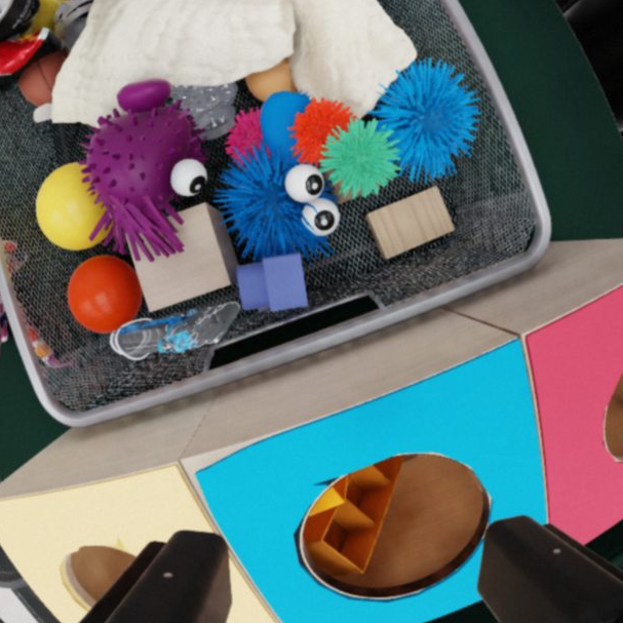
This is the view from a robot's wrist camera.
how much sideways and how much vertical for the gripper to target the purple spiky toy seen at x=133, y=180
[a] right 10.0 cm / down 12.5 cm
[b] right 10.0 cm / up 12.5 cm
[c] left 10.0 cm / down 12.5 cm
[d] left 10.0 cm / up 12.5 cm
d

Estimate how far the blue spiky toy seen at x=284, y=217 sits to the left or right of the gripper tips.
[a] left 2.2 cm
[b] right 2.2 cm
a

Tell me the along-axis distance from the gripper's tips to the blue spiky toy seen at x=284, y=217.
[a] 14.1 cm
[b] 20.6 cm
a

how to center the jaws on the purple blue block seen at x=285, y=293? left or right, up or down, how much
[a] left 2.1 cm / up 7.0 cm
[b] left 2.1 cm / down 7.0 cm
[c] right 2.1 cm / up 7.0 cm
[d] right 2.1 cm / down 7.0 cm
a

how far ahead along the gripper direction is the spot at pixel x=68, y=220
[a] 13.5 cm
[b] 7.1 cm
a

